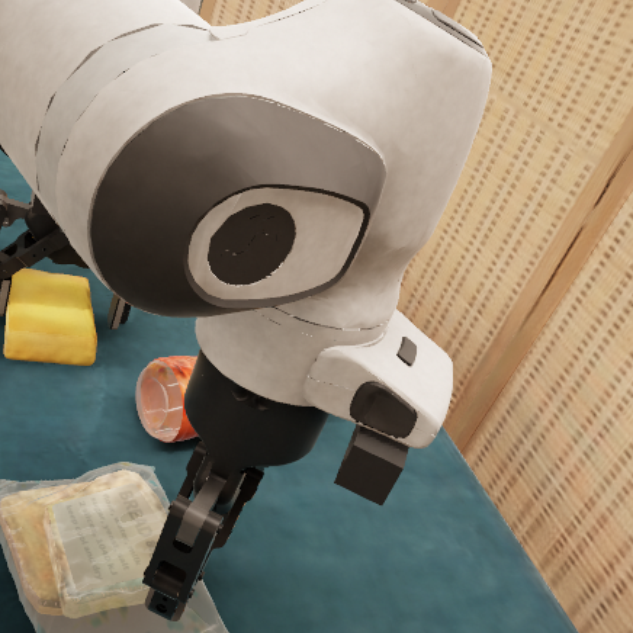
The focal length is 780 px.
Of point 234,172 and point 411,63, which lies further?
point 411,63

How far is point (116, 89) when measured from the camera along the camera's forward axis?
0.246m

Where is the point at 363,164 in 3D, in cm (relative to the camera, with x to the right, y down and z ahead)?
(1.7, -5.4, 27.7)

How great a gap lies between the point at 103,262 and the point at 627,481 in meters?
0.727

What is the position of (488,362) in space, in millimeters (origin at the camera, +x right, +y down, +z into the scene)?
(222, 59, 1004)

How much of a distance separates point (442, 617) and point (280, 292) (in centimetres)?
37.8

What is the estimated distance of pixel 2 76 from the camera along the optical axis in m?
0.287

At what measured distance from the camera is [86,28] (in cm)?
26.9

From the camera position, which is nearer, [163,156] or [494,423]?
[163,156]

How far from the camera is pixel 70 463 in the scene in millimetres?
559

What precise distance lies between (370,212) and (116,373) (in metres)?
0.430

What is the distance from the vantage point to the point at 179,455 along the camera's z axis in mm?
606

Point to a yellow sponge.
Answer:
(32,325)

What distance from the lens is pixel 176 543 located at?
37.9 cm

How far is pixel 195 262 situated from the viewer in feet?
0.828

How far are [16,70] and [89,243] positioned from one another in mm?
78

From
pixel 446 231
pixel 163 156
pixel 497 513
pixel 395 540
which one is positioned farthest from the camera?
pixel 446 231

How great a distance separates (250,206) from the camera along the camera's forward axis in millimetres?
249
